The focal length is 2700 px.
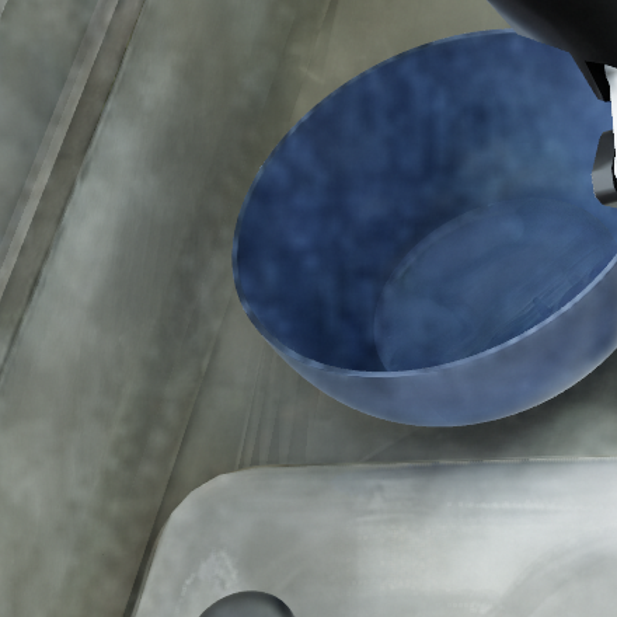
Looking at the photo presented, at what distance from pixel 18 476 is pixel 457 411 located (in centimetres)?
16.4

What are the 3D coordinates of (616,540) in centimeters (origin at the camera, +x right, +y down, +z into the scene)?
(10.6, 8.0, 93.3)

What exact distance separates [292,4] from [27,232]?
223 millimetres

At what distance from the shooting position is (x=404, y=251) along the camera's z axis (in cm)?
107.2

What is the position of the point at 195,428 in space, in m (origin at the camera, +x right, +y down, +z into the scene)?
(-0.045, 0.047, 1.065)

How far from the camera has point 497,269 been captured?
104.8 centimetres

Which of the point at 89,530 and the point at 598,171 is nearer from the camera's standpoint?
the point at 598,171

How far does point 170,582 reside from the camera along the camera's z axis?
99.7 cm

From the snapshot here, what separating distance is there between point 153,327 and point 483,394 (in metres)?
0.18

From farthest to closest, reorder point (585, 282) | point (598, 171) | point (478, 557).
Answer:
point (585, 282) > point (478, 557) > point (598, 171)

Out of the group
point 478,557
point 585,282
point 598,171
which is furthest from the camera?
point 585,282

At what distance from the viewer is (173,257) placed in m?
1.10

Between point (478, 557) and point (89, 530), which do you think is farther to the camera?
point (89, 530)

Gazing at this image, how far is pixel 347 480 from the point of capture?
39.13 inches

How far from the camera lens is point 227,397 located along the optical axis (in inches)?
42.07

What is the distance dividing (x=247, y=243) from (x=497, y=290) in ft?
0.32

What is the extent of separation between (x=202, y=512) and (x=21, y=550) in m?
0.07

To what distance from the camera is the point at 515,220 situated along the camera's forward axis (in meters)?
1.06

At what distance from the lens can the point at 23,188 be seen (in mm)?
1041

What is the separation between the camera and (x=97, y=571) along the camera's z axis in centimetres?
102.9

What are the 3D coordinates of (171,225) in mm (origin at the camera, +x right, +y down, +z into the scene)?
(-56, -34, 1104)

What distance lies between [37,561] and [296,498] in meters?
0.10
